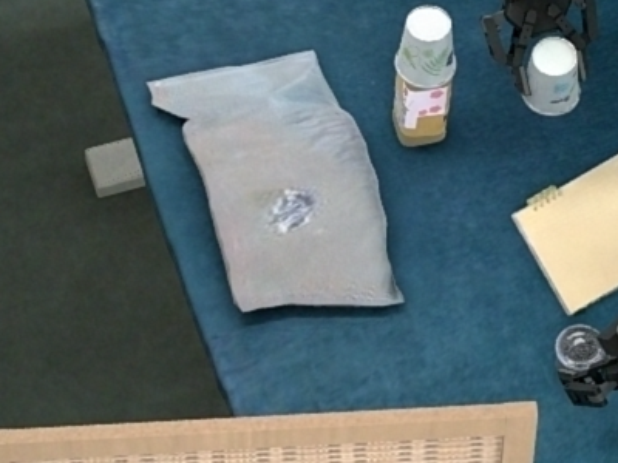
[INFO] camera-to-spot at pixel (155, 107) distance (meters): 4.59
[INFO] the grey bag @ (281, 198) observed depth (meters): 4.47
[INFO] camera depth of the yellow notebook @ (598, 246) (meters): 4.49
[INFO] the paper cup @ (422, 33) range from camera (meters): 4.40
[INFO] the spot at pixel (193, 187) depth (meters): 4.54
[INFO] closer to camera (the spot at pixel (201, 264) vs the spot at pixel (175, 440)): spot at pixel (175, 440)
[INFO] the spot at pixel (170, 122) range from camera (meters): 4.58
